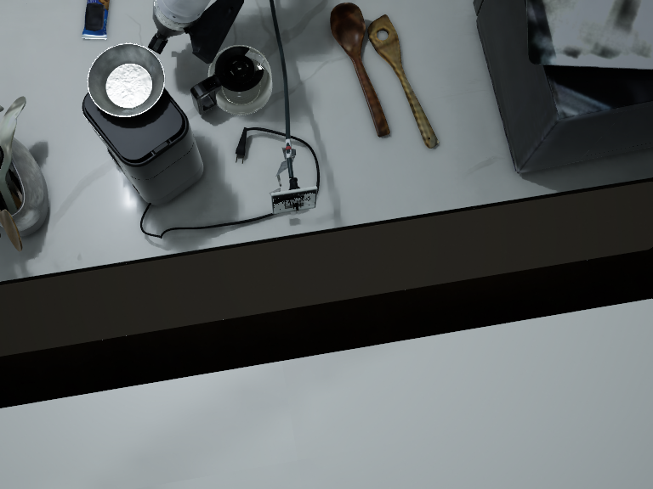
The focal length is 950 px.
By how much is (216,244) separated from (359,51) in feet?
1.625

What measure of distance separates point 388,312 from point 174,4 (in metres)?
1.399

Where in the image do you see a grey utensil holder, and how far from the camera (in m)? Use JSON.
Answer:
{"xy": [34, 177], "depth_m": 1.810}

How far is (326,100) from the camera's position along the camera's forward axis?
1.937 meters

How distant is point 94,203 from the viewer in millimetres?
1874

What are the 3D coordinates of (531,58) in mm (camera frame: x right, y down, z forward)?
(341, -310, 1579)

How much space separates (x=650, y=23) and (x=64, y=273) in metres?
1.173

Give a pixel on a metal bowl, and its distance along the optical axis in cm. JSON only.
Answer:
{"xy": [137, 81], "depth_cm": 166.2}

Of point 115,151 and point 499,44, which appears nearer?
point 115,151

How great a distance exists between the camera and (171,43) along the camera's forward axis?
1954 mm

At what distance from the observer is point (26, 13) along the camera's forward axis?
1.960m

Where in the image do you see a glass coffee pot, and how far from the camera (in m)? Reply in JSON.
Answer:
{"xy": [230, 70], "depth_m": 1.844}

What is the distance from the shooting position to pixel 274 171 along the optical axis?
74.81 inches

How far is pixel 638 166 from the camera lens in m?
1.925

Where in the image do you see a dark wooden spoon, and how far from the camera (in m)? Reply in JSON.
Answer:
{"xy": [353, 27], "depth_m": 1.956}

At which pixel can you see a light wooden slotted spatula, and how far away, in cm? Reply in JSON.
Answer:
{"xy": [380, 24], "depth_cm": 197.2}

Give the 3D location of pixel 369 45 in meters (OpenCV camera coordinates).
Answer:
(0.089, -0.413, 1.966)

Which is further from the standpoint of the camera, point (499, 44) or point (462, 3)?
point (462, 3)

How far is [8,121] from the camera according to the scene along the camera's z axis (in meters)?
1.747

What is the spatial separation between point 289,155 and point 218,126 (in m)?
0.295

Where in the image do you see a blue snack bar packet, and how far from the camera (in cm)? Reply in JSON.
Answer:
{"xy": [92, 30], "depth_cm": 194.5}

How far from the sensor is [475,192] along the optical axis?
74.91 inches

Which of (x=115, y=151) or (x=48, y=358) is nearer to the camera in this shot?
(x=115, y=151)
